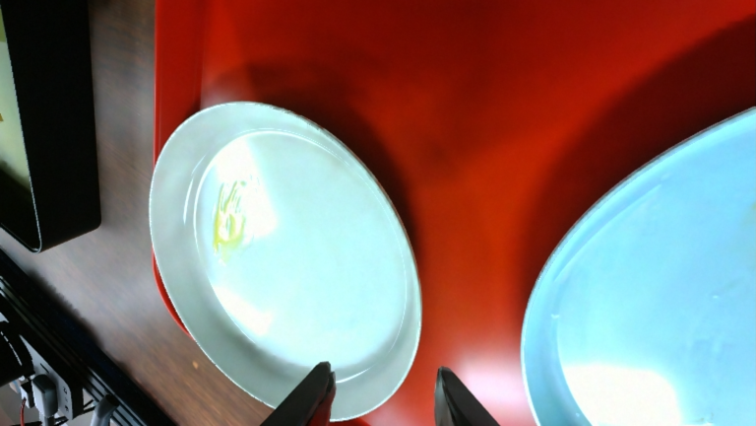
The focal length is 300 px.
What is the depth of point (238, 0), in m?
0.15
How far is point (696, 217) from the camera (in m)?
0.10
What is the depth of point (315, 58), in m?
0.14
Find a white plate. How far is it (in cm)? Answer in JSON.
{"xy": [292, 256], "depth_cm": 17.8}
